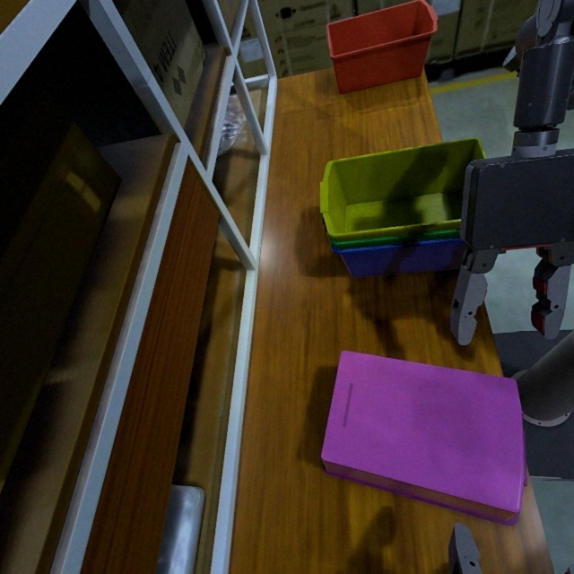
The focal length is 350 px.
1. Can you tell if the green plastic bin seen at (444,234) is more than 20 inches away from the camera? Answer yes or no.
yes
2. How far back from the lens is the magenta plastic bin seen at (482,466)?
20.0 inches
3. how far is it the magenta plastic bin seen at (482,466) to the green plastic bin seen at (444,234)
15.8 inches
